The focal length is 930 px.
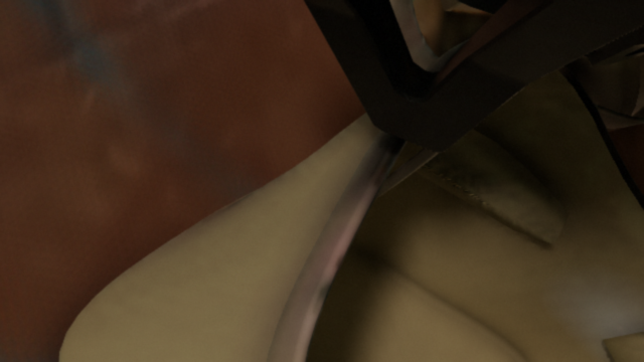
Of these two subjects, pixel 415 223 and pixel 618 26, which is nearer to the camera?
pixel 618 26

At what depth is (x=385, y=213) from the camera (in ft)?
0.998

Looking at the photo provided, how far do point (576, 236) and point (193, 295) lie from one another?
123mm

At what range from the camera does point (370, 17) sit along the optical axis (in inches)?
5.70

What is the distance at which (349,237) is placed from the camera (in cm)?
17.7

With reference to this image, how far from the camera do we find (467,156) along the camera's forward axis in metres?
0.253

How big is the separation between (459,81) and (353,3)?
0.068ft

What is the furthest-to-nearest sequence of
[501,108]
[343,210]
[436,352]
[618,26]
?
1. [436,352]
2. [501,108]
3. [343,210]
4. [618,26]

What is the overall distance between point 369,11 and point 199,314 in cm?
8.9

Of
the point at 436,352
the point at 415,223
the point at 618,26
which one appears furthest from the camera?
the point at 436,352

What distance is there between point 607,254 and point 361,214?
0.120m

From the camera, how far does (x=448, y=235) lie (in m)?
0.301

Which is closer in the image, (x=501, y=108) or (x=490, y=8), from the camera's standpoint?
(x=490, y=8)

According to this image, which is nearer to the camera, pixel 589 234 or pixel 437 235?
pixel 589 234

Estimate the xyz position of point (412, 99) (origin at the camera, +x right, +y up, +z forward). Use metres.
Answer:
(0.015, 0.014, 0.156)

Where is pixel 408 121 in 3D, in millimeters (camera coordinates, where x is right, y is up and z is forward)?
(15, 10, 162)

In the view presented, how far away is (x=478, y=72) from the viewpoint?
14.0 cm

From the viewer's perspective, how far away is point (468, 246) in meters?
0.301

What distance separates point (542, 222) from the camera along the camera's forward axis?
0.261 metres

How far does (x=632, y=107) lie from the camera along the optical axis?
438mm

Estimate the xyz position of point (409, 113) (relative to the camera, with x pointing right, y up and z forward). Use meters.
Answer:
(0.015, 0.012, 0.160)

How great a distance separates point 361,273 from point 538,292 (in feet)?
0.197

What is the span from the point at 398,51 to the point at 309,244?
0.174ft
